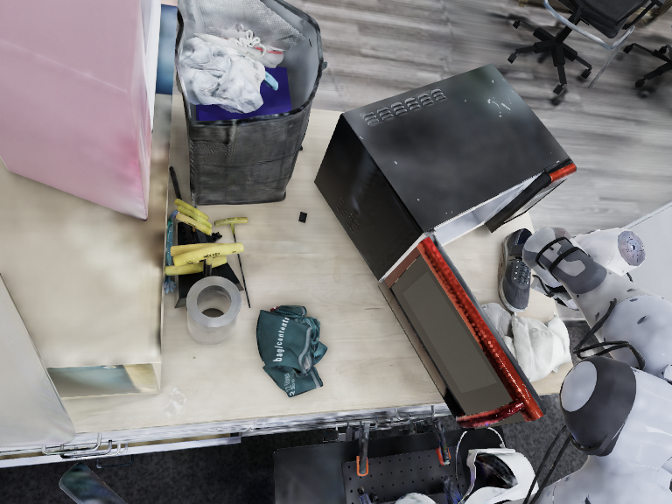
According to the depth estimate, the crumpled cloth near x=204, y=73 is 90.5 cm from the camera.
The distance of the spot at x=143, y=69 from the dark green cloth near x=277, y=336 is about 58.5 cm.
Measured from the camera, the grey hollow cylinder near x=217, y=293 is 93.0 cm away.
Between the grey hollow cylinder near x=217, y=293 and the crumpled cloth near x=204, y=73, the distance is 43.5 cm.
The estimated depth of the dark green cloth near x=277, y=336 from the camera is 98.5 cm.
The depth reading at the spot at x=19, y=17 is 46.6 cm.
